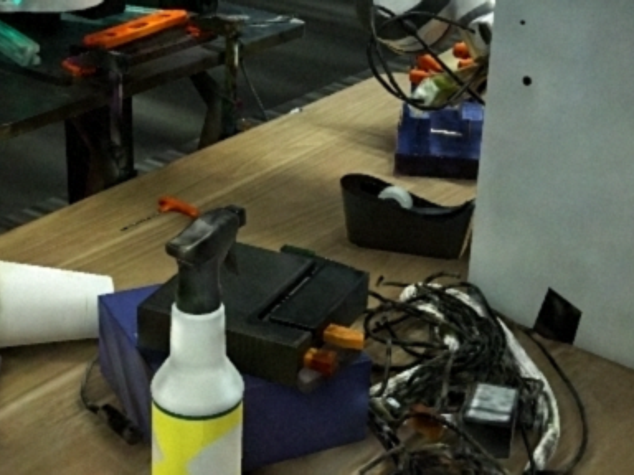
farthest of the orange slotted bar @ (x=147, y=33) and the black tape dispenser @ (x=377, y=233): the orange slotted bar
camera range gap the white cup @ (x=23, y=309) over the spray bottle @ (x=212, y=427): 24 centimetres
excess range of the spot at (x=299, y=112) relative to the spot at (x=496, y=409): 76 centimetres
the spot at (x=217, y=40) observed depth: 180 centimetres
